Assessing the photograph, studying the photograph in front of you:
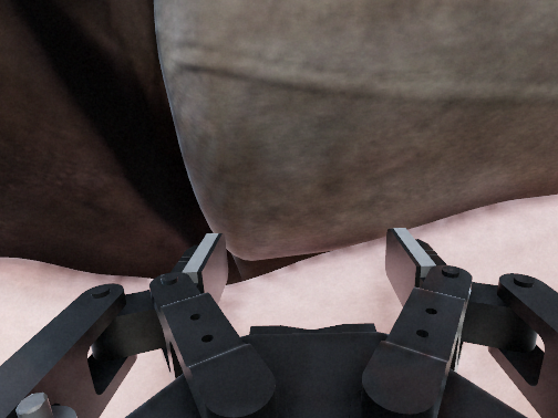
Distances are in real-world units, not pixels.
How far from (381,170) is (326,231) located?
5.1 cm

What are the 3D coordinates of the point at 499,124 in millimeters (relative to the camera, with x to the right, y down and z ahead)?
(97, -37, 152)

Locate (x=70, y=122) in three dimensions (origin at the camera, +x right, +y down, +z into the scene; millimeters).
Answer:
(-86, -36, 151)

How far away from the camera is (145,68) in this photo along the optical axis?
13.9 centimetres

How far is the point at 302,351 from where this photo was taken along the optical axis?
79mm

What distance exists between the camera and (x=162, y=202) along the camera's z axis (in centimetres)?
20.4

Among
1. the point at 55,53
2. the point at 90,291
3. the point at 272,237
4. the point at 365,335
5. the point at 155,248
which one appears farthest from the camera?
the point at 155,248

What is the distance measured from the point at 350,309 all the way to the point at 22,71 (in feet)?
0.560

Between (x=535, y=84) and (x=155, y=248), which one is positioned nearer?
(x=535, y=84)

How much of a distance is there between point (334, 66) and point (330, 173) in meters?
0.047

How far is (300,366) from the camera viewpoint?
2.93 inches

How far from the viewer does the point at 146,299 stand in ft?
0.363

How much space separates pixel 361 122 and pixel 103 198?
0.139 meters

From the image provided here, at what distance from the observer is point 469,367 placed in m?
0.170

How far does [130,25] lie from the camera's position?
0.126m

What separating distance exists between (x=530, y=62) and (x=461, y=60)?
3.0 centimetres

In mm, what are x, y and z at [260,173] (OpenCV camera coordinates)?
(-7, -15, 149)

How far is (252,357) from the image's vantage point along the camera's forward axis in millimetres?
66

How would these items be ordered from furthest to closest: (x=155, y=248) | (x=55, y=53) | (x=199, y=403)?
(x=155, y=248) > (x=55, y=53) > (x=199, y=403)

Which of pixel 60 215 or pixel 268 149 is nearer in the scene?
pixel 268 149

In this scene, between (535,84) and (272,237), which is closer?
(535,84)

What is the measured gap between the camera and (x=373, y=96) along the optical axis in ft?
0.431

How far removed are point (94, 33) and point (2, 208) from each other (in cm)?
11.9
